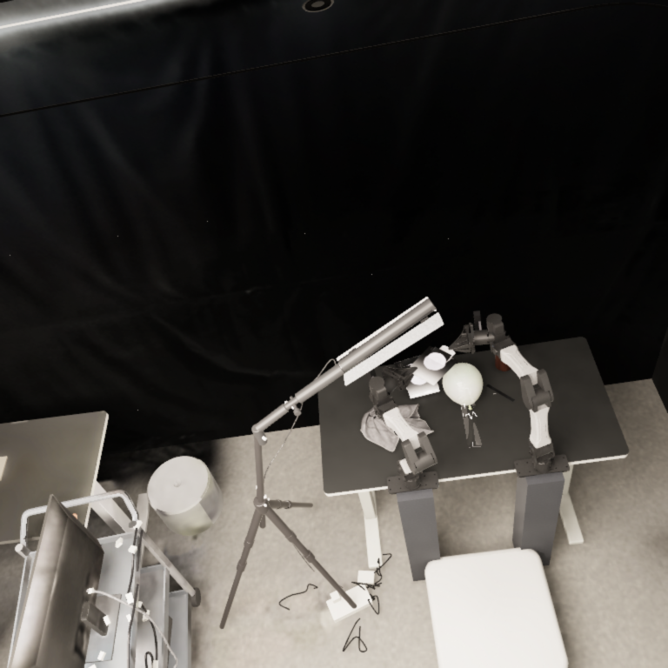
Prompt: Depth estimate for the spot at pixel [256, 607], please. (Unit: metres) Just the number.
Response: 3.30

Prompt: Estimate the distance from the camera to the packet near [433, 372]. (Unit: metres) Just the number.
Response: 2.59

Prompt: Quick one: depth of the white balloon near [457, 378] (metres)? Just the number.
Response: 2.79

